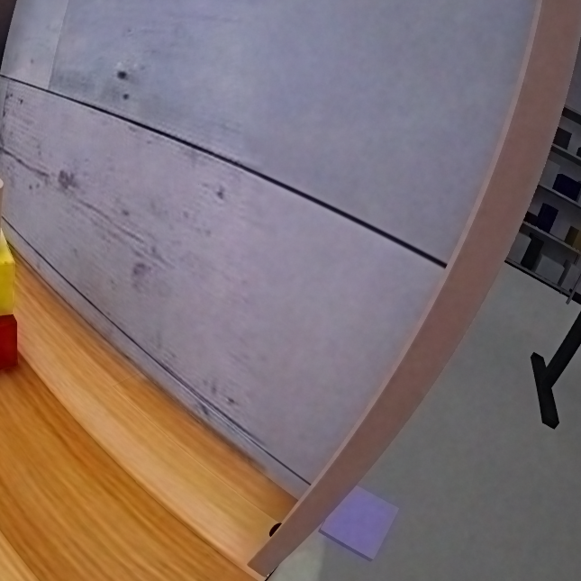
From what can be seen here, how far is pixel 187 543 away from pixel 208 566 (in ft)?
0.040

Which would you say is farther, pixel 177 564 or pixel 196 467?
pixel 196 467

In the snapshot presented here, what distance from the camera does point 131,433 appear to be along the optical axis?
0.162 m

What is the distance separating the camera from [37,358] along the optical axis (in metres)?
0.173

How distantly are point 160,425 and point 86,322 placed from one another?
0.276 feet

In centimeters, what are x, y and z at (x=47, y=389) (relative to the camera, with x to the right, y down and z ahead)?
(-11.3, 5.1, 16.0)

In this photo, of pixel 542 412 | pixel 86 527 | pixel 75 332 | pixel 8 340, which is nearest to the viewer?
pixel 86 527

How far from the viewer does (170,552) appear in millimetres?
122

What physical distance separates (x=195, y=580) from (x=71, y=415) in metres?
0.091

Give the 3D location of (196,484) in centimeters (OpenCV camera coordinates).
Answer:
(-3.7, 8.4, 15.4)

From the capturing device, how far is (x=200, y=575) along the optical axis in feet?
0.387

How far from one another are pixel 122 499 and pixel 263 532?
5.8cm

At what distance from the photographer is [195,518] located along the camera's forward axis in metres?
0.139

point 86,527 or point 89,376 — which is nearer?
point 86,527

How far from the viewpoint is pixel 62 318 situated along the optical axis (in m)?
0.207

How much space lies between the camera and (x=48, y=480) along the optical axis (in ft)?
0.404

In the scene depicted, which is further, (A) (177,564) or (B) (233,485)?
(B) (233,485)

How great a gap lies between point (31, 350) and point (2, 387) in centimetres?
3.1

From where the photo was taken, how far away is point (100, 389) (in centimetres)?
17.6

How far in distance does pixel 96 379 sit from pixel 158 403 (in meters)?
0.033

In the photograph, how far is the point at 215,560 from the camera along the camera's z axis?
0.412ft

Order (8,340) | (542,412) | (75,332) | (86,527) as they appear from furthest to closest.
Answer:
(542,412)
(75,332)
(8,340)
(86,527)

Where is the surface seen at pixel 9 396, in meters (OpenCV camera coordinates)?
(-0.125, 0.053, 0.145)
